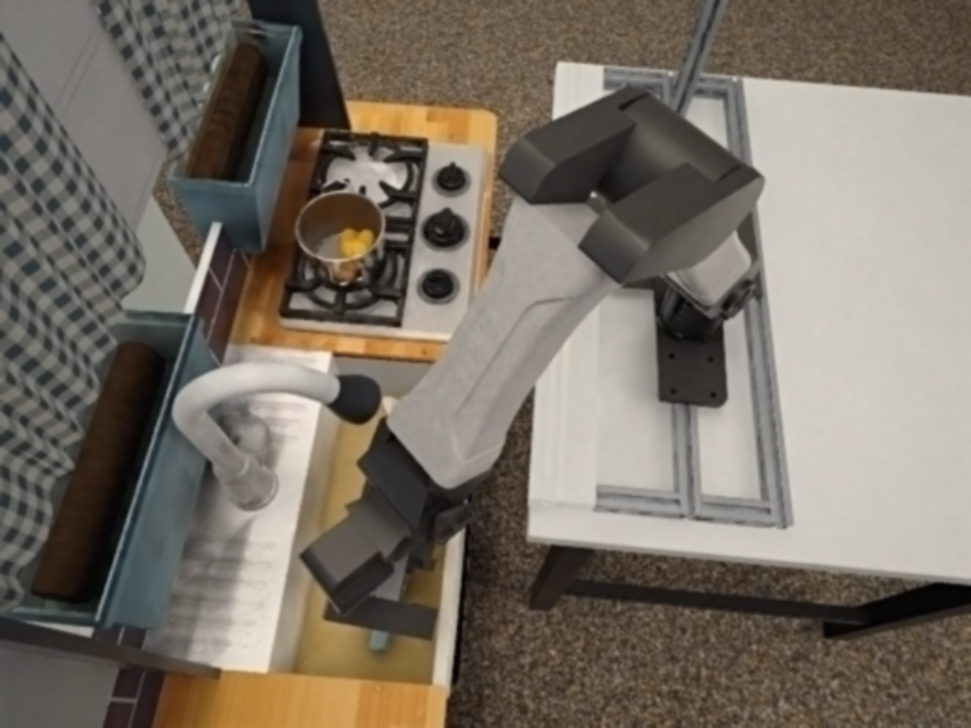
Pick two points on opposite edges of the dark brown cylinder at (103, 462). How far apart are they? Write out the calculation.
Physical size ≈ 20.9 cm
Opposite edges: (57, 602), (144, 343)
Apparent size = √((144 - 57)² + (602 - 343)²) = 273 px
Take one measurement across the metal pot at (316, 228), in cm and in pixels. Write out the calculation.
Physical size ≈ 9.4 cm
Opposite edges: (305, 253), (385, 219)
Apparent size = √((385 - 305)² + (253 - 219)²) = 87 px
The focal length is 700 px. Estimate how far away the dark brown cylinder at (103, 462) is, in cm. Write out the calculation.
Depth = focal length · physical size / apparent size = 700 · 20.9 / 273 = 53.6 cm
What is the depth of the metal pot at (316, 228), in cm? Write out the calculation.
Depth = focal length · physical size / apparent size = 700 · 9.4 / 87 = 75.6 cm
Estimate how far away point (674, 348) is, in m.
0.724
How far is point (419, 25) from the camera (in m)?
1.814
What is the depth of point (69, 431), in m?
0.468
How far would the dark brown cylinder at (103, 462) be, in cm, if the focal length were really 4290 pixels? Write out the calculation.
Depth = focal length · physical size / apparent size = 4290 · 20.9 / 273 = 328.4 cm
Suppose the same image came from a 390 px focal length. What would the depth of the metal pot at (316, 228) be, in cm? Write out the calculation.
Depth = focal length · physical size / apparent size = 390 · 9.4 / 87 = 42.1 cm
